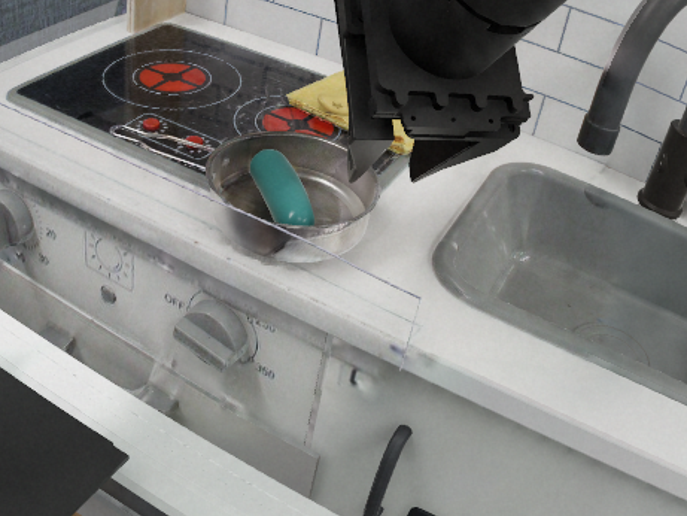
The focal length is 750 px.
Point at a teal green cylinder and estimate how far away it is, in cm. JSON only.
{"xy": [285, 185], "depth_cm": 41.2}
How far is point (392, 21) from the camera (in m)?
0.33
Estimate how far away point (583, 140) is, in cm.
41.1
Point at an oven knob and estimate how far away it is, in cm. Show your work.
Position in the image: (218, 334)
Edge pixels: (189, 310), (238, 359)
Span in pixels = √((238 - 189)² + (359 - 310)²) = 69 px
Physical span ≈ 4.1 cm
Depth = focal length · physical span / span in pixels = 750 · 4.1 / 69 = 44.6 cm
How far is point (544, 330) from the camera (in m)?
0.39
